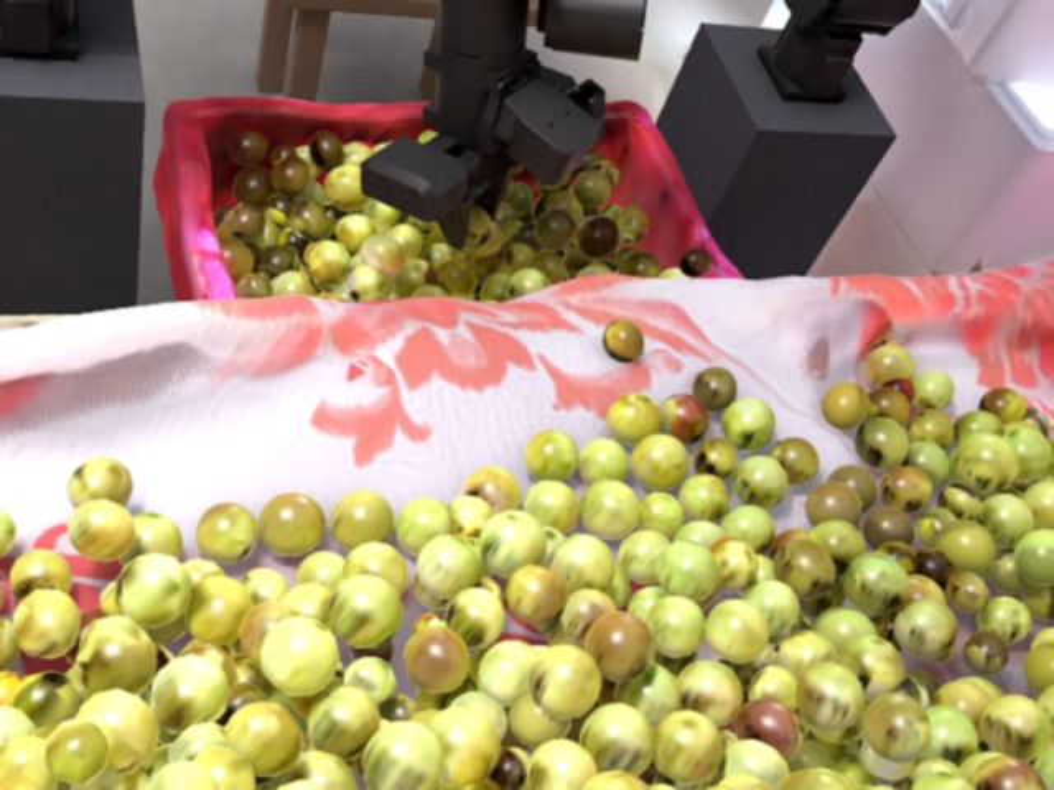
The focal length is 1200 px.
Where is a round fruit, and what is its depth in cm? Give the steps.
Position in the image: (476, 241)
Edge pixels: (476, 248), (484, 209)
Size in the image = sqrt((484 - 476)^2 + (248 - 209)^2) = 40 px
Real size: about 2.8 cm
Distance = focal length * real size / size in the image = 1200 * 2.8 / 40 = 84.0 cm
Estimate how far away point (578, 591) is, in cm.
60.2
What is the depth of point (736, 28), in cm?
106.9
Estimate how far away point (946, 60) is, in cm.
117.2
